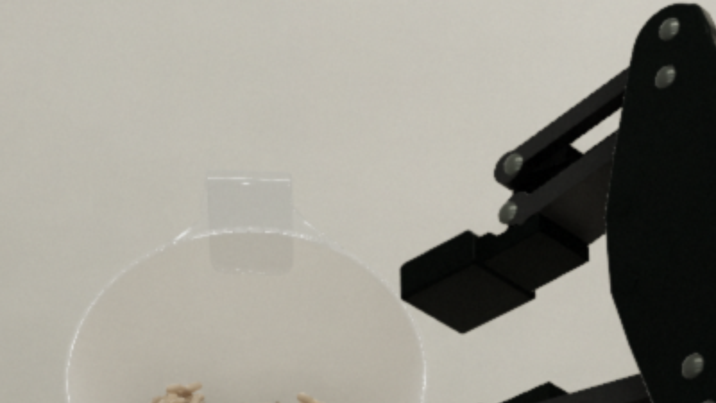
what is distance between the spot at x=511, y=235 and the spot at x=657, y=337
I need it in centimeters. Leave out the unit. 5.3
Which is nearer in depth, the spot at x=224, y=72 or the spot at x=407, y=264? spot at x=407, y=264
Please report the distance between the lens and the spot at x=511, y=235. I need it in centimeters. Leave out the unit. 51.8
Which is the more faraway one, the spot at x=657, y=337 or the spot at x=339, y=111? spot at x=339, y=111
